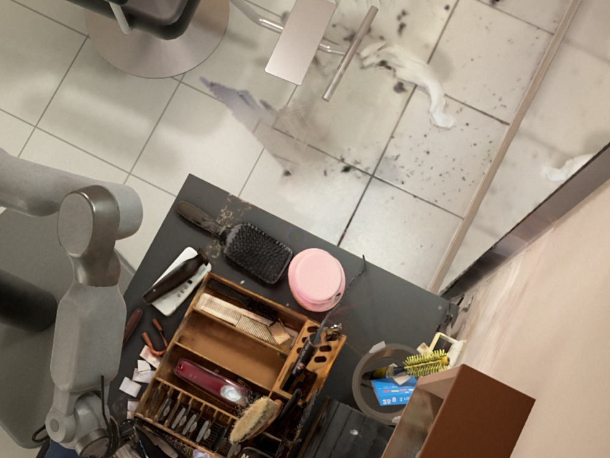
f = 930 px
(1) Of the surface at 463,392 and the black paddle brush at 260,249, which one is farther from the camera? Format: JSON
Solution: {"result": "black paddle brush at 260,249"}
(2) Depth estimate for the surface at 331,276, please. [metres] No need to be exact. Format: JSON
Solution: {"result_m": 1.8}
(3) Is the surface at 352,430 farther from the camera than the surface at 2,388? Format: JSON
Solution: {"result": false}
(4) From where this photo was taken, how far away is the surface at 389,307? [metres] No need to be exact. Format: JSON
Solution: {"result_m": 1.9}
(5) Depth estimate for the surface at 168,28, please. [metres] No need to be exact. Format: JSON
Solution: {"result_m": 2.5}
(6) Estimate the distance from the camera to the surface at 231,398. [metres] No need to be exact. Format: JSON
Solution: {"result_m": 1.8}
